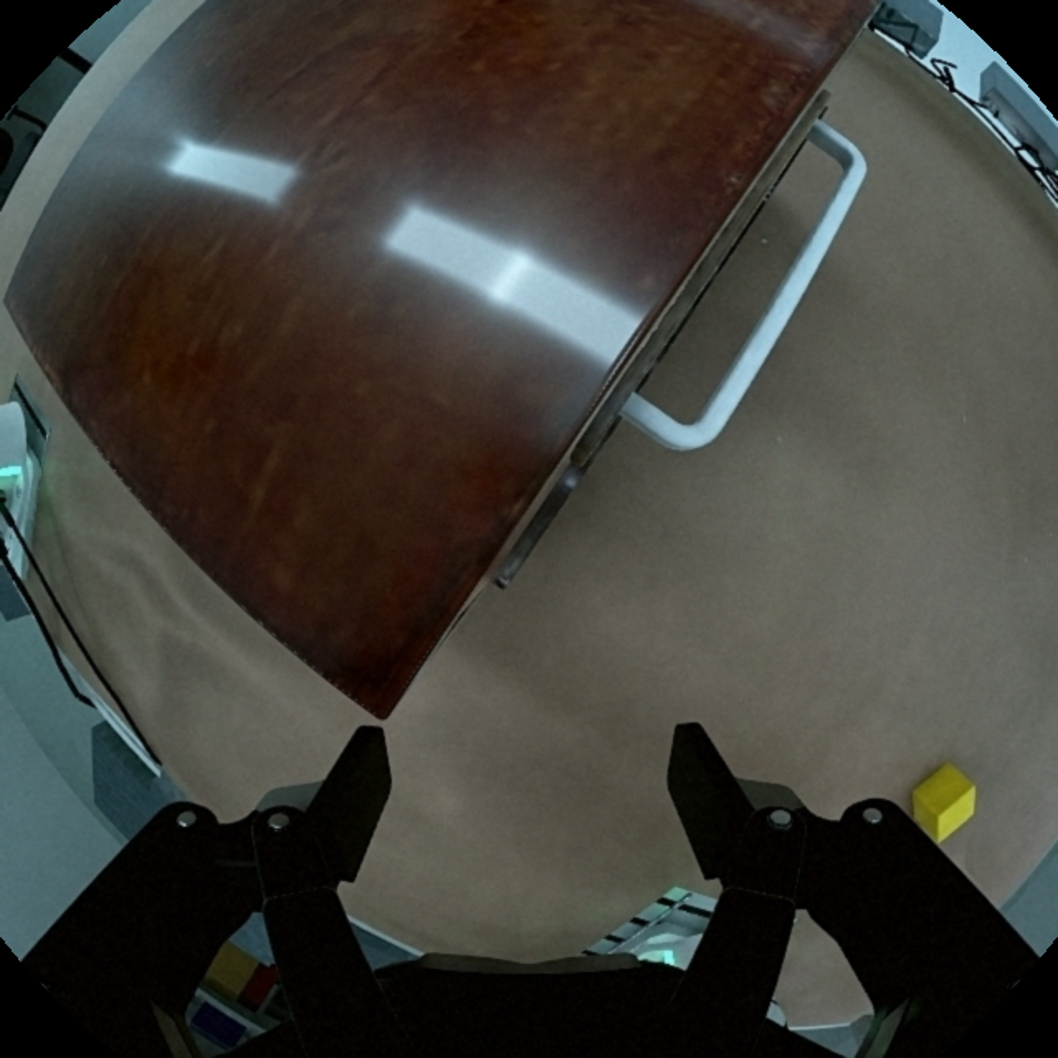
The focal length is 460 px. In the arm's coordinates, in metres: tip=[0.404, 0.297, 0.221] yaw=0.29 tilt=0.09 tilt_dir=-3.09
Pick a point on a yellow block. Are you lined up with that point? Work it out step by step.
Yellow block: pixel (941, 802)
Spot straight below the gripper: (553, 589)
Gap right in the picture ≈ 0.369 m
Gap up in the picture ≈ -0.209 m
Picture right, in the arm's axes = (cos(yaw), sin(yaw)) = (cos(0.29), sin(0.29)) = (0.958, 0.286)
Picture up, in the arm's axes = (-sin(yaw), cos(yaw)) = (-0.286, 0.958)
Move = gap right × picture right + gap up × picture up = 0.369 × (0.958, 0.286) + (-0.209) × (-0.286, 0.958) = (0.413, -0.095) m
Target = tip + move = (0.404, 0.297) + (0.413, -0.095) = (0.817, 0.202) m
Length of the move = √(0.413² + (-0.095)²) = 0.424 m
Lined up (within 0.02 m)? 0.424 ≥ 0.02, so no
